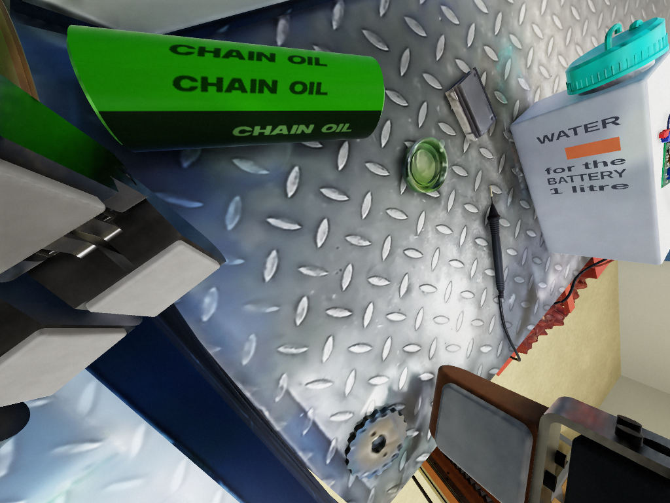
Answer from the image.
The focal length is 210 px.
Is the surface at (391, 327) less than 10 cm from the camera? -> No.
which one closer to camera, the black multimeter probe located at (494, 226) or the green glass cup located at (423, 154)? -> The closer one is the green glass cup.
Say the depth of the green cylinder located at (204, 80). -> Roughly 9.7 cm from the viewpoint.
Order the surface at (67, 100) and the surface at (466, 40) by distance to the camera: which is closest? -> The surface at (67, 100) is nearer the lens.
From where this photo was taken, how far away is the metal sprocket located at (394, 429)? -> Maybe 22.8 cm.
